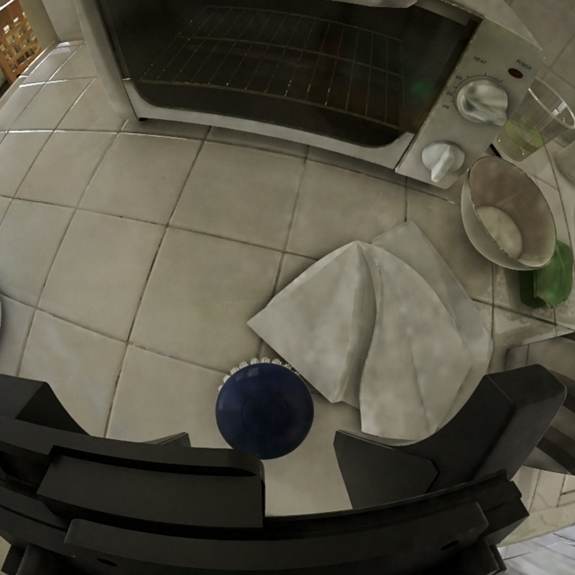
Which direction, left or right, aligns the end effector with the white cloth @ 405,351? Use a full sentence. With respect to the fingers, the white cloth @ 405,351 is located on the right.
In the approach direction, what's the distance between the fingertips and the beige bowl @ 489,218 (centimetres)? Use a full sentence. Along the tool axis, the beige bowl @ 489,218 sits beyond the tool tip by 17.4 cm.
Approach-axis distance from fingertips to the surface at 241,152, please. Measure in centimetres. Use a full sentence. The forward offset of the surface at 241,152 from the gripper's fingertips along the gripper's axis is 23.5 cm.
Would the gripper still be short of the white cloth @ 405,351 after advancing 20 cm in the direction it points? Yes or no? No.
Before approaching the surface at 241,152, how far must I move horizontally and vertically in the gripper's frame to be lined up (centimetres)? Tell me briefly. You'd move 1.6 cm left and 13.7 cm up.
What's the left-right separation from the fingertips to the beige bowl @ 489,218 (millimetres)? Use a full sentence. Measured left/right from the fingertips, the beige bowl @ 489,218 sits 252 mm right.
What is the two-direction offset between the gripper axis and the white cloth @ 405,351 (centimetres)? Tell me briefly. Go 12.1 cm right and 1.6 cm down.
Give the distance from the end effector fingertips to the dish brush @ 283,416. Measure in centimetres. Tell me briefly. The dish brush @ 283,416 lies roughly 2.1 cm from the fingertips.
